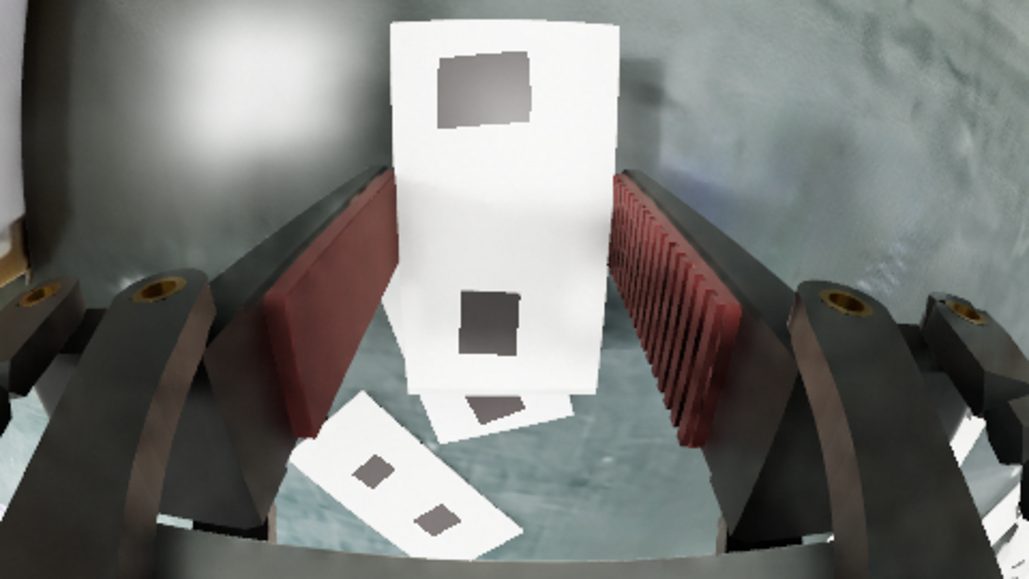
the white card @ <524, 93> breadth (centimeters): 4.9
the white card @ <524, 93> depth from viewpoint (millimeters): 104
